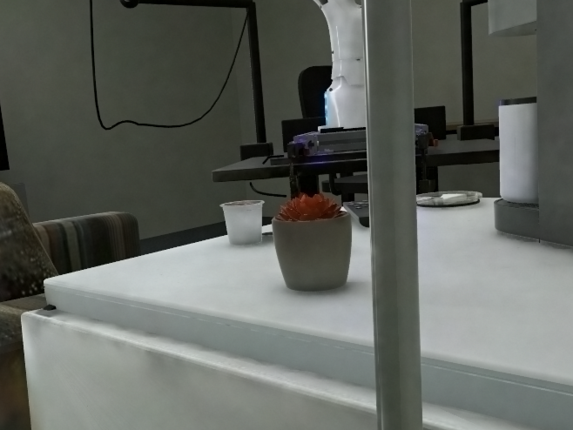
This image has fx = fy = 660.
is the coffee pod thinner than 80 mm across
yes
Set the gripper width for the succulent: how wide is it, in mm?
58 mm
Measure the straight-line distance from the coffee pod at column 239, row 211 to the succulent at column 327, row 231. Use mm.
240 mm
